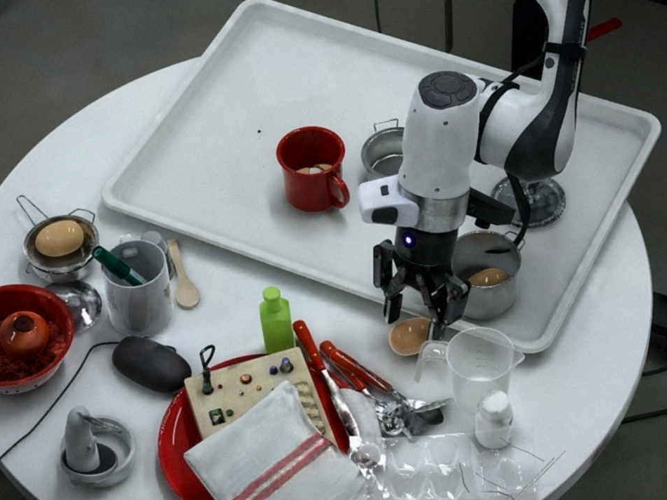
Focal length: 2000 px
Measured in 3D, the distance from the clear measuring cup @ x=466, y=357 to the red mug @ x=327, y=184 is 0.33 m.
Measured in 3D, the distance from the spot at x=433, y=395 to the white towel @ x=307, y=472 is 0.23 m.
Taking depth into account, the spot at x=566, y=298 and the black computer mouse @ x=141, y=369 are 0.54 m apart.
By my estimate, the red mug @ x=327, y=184 is 2.65 m from the camera.
In camera coordinates, the clear measuring cup @ x=466, y=357 has a depth of 2.47 m.
The image puts the black computer mouse @ x=141, y=369 at a depth of 2.49 m.
From the lens, the spot at x=566, y=298 is about 2.54 m away.
